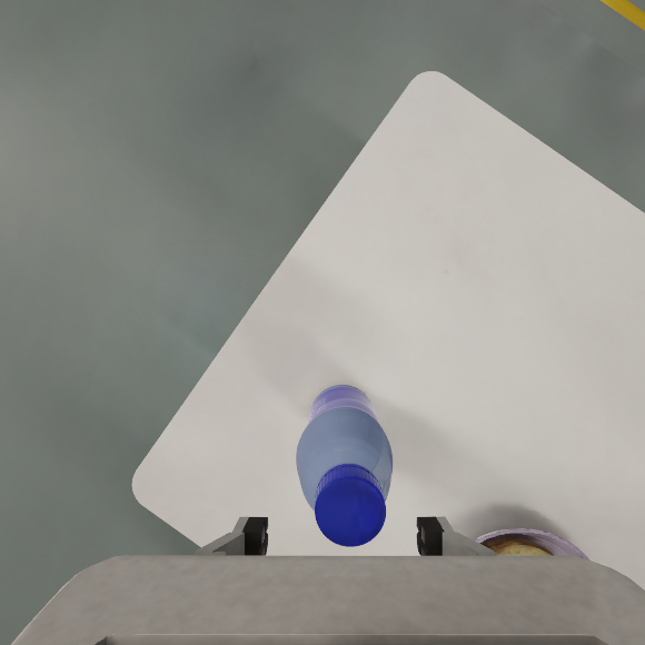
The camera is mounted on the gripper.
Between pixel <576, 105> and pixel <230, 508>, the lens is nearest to pixel <230, 508>.
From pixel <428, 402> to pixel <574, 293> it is 21.0 cm.
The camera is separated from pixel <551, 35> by 105.8 cm.
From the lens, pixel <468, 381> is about 40.2 cm away.
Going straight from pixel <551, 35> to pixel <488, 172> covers 108.7 cm.
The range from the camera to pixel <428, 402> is 40.3 cm.
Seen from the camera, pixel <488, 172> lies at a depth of 40.4 cm.
